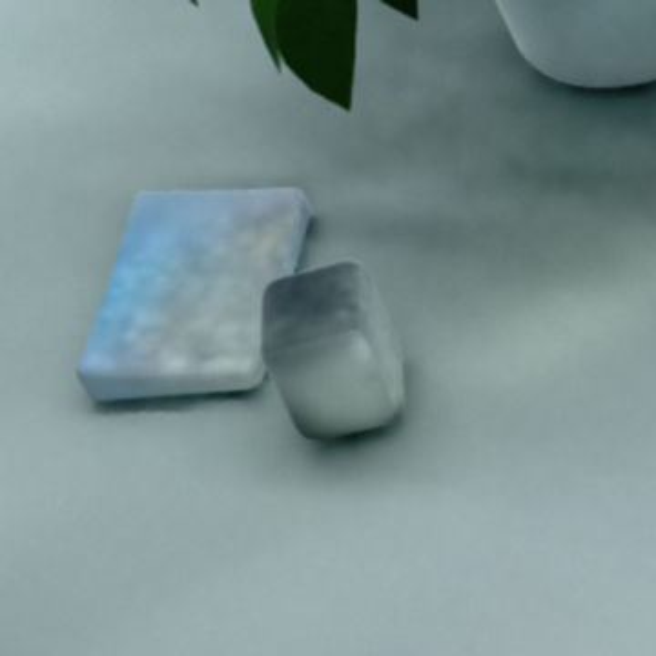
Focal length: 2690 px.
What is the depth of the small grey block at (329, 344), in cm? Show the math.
Actual size ≈ 7.3 cm
Opposite edges: (309, 270), (353, 431)
Apparent size = √((353 - 309)² + (431 - 270)²) = 167 px
Distance = focal length · actual size / apparent size = 2690 · 7.3 / 167 = 117.6 cm
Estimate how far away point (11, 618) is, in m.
1.152
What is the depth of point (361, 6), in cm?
140.0
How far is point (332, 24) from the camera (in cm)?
125.4
